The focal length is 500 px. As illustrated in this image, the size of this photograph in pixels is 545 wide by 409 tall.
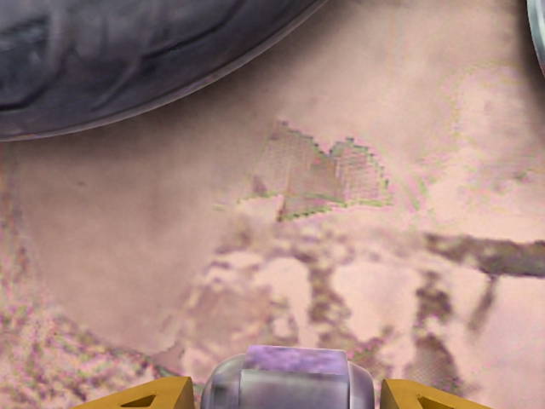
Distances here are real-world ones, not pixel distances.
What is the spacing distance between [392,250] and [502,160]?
53 millimetres

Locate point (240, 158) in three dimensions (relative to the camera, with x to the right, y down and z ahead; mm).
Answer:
(-12, -18, 192)

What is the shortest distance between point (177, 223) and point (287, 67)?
7.4cm

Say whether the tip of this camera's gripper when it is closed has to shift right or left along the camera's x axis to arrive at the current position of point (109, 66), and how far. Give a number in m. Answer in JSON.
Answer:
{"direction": "left", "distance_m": 0.044}

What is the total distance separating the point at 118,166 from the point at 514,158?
151mm

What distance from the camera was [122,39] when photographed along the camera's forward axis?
12.0 centimetres

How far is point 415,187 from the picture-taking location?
18.8 cm

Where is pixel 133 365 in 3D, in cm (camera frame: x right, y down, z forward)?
(-5.5, 6.4, 19.5)

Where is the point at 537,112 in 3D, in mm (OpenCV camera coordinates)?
(99, -34, 184)

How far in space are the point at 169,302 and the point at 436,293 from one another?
0.102m

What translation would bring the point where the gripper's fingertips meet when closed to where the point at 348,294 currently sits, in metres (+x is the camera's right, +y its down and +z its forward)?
(0.026, -0.001, 0.098)

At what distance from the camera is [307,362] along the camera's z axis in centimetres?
8.6

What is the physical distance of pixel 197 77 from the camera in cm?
14.5

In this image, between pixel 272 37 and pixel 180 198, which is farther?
pixel 180 198

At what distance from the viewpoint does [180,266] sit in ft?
0.636

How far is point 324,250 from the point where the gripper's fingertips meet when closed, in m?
0.102

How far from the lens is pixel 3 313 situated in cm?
19.9

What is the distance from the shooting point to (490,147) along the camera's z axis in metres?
0.186

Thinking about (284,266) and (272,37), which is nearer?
(272,37)

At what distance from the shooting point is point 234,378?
84 mm

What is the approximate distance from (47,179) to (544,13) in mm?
193

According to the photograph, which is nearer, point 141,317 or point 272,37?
point 272,37

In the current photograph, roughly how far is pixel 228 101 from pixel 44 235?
0.091 meters

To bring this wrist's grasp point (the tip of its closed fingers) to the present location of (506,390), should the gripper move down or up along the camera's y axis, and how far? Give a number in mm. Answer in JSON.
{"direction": "down", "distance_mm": 35}

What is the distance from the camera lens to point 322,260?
0.190 meters
